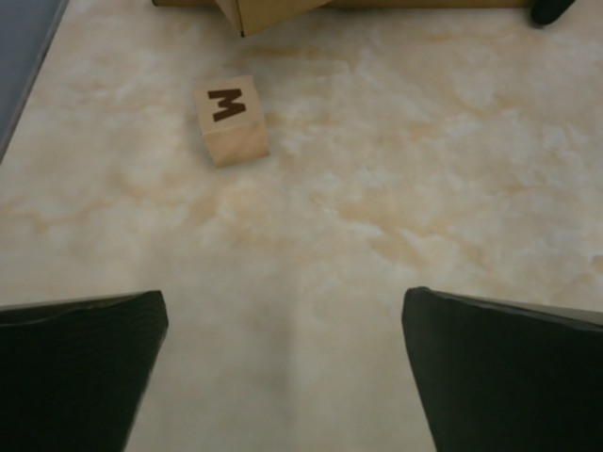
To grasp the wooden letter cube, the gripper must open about 3.0cm.
